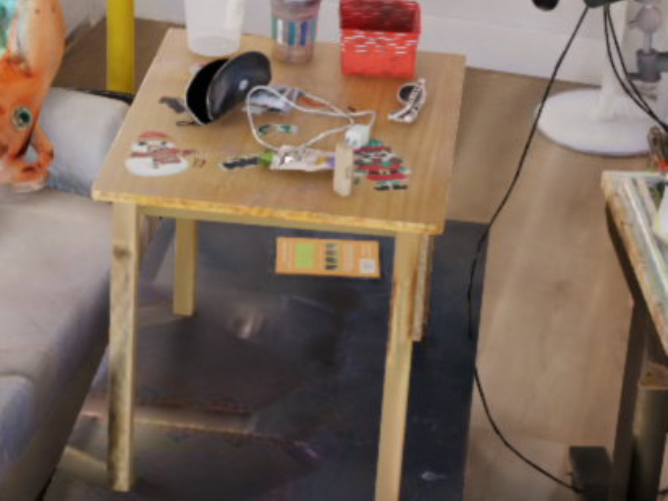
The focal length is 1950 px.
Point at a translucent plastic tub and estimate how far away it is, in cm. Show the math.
Location: (209, 7)
Opposite edges: (184, 5), (243, 5)
Span in pixels = 243 - 184 = 59 px
True span: about 9.7 cm
Distance = focal length * true span / span in pixels = 1950 * 9.7 / 59 = 320.6 cm
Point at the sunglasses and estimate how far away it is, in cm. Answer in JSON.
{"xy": [408, 91], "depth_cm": 309.6}
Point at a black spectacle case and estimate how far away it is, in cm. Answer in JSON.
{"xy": [204, 92], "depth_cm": 303.8}
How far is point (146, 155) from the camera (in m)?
2.889
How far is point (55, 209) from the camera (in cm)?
392.8
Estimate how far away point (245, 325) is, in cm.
349.1
